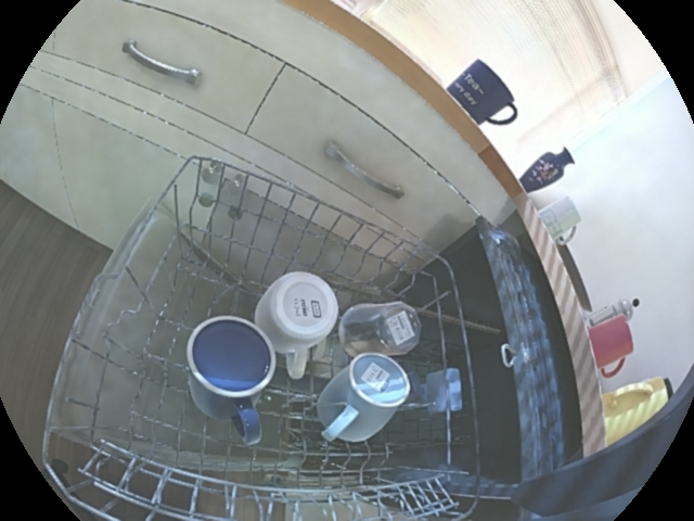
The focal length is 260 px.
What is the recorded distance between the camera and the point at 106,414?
20.0cm

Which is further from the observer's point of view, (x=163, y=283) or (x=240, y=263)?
(x=240, y=263)

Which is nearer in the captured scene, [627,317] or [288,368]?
[288,368]

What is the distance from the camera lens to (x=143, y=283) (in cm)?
32.3

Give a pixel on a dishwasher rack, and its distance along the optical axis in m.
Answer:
(441, 386), 0.316 m

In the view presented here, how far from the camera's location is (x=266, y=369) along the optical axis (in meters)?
0.212

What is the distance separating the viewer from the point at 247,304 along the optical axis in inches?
22.52

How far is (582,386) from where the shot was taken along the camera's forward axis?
189 millimetres

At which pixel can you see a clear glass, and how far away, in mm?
(397,338), 279 mm

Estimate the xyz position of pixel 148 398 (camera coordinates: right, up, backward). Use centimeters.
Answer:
(-32.2, -22.4, -28.5)

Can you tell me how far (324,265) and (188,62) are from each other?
1.560 feet

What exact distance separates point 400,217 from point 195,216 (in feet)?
1.337

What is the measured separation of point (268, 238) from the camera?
1.671 ft

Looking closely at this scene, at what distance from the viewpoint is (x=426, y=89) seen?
264 mm

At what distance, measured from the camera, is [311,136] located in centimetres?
32.6

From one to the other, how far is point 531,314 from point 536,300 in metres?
0.059

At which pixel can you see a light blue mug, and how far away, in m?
(369, 394), 0.242 m

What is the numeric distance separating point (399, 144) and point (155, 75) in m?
0.375

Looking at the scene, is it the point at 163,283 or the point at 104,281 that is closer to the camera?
the point at 104,281

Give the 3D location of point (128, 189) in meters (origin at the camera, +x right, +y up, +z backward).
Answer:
(-0.464, 0.151, -0.392)

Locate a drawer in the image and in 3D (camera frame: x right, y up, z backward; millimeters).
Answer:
(219, 85), at (-169, 232, -256)

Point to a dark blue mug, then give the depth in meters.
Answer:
(245, 369), 0.203 meters
